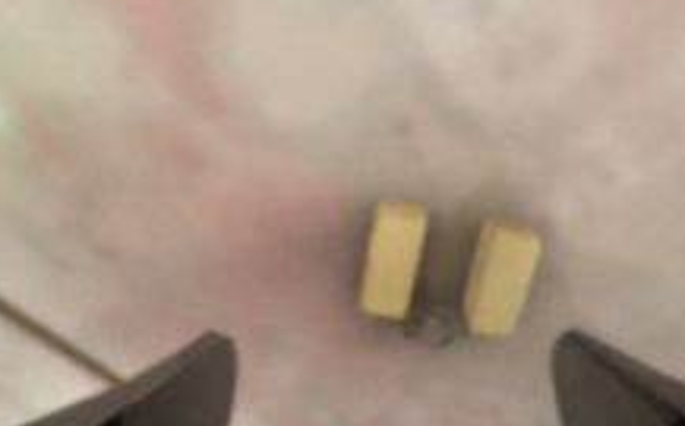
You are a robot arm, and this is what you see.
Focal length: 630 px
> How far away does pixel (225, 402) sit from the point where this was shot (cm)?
It's roughly 13.9cm from the lens.
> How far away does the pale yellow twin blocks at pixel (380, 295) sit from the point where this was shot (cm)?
It's roughly 16.8cm from the lens.
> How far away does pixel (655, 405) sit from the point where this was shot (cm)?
It's roughly 8.8cm from the lens.
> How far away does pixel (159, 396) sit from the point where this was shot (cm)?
It's roughly 10.1cm from the lens.
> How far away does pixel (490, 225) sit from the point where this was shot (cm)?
It's roughly 16.6cm from the lens.
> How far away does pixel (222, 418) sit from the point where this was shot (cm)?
It's roughly 13.5cm from the lens.
